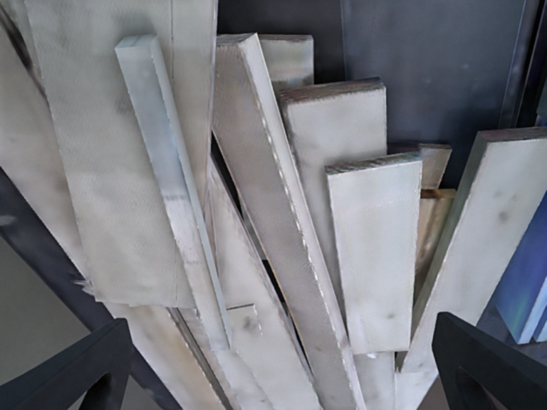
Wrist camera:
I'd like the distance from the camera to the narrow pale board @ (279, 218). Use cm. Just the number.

28.3

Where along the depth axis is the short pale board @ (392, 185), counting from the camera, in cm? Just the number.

25.8

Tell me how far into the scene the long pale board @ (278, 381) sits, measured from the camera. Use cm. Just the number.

45.2

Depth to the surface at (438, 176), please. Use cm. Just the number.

31.7

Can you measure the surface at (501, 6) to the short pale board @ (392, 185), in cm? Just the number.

13.2

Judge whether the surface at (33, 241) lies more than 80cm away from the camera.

no

